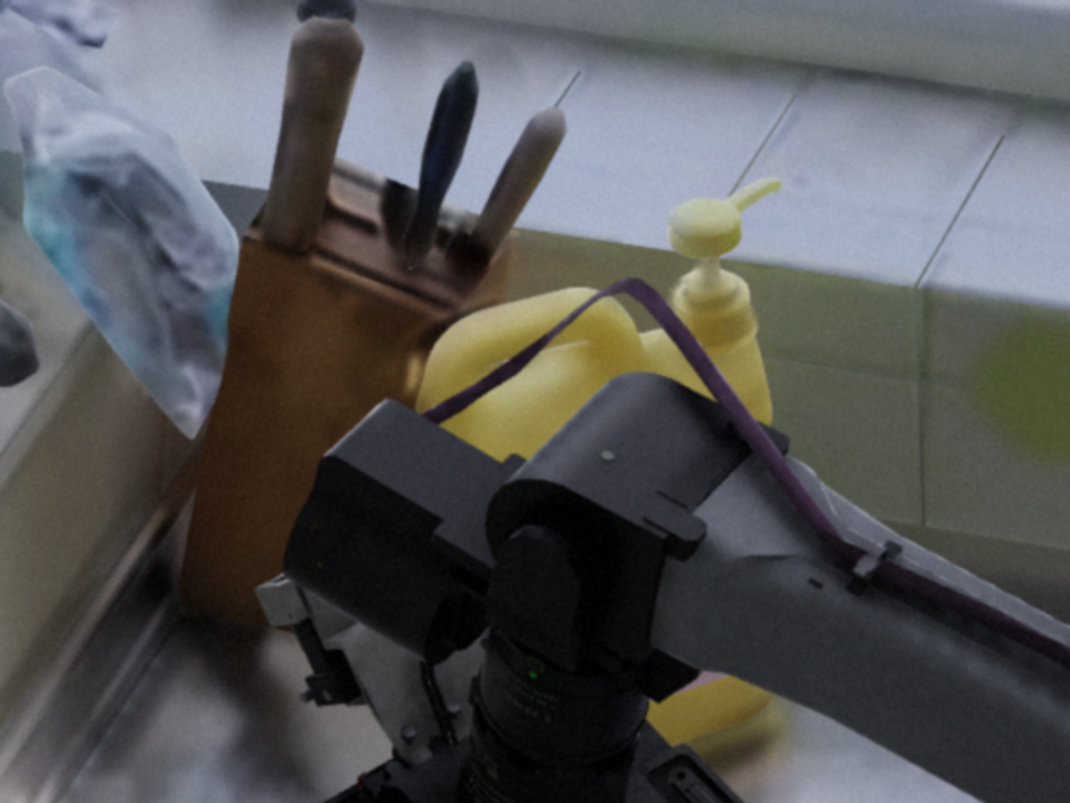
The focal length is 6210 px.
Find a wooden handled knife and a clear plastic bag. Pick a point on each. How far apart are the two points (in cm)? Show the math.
Wooden handled knife: at (309, 158), depth: about 262.0 cm
Clear plastic bag: at (82, 167), depth: about 268.4 cm
Gap across the image: about 9.9 cm
Depth gap = 268.4 - 262.0 = 6.4 cm
Straight-line distance = sqrt(gap across the image^2 + depth gap^2) = sqrt(9.9^2 + 6.4^2) = 11.8 cm
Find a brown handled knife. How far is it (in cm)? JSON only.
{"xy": [512, 188], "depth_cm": 260.6}
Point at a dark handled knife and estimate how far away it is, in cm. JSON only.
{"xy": [441, 136], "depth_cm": 259.3}
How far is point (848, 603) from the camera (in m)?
1.96
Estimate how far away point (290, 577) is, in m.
2.09
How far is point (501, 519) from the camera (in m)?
2.00
